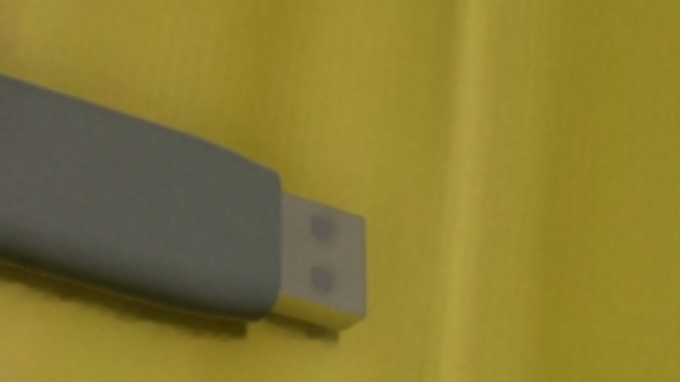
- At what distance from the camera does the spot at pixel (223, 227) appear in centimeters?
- 23.1 cm
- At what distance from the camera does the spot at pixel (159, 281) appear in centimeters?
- 22.5 cm
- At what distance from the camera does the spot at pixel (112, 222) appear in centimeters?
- 22.3 cm
